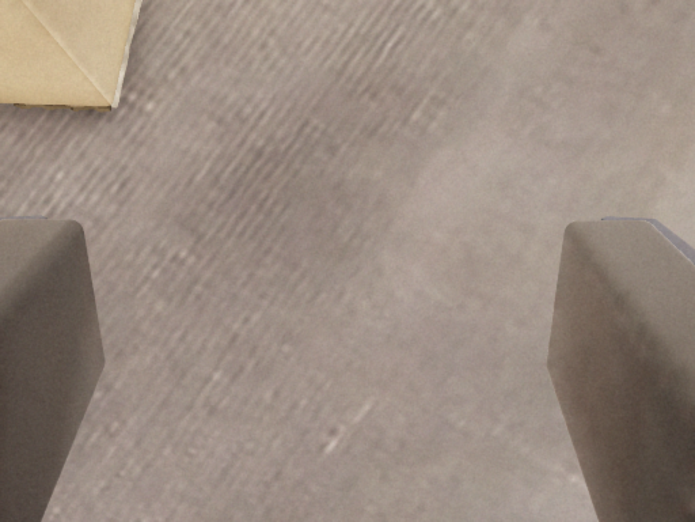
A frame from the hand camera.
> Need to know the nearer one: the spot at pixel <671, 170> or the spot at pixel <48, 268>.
spot at pixel <48, 268>
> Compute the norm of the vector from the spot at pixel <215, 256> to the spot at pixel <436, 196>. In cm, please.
5.3
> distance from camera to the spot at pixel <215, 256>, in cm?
18.2
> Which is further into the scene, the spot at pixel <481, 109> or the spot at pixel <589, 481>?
spot at pixel <481, 109>
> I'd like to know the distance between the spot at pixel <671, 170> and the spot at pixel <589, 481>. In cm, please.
12.7
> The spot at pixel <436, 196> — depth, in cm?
18.6
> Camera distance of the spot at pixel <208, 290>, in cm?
18.0
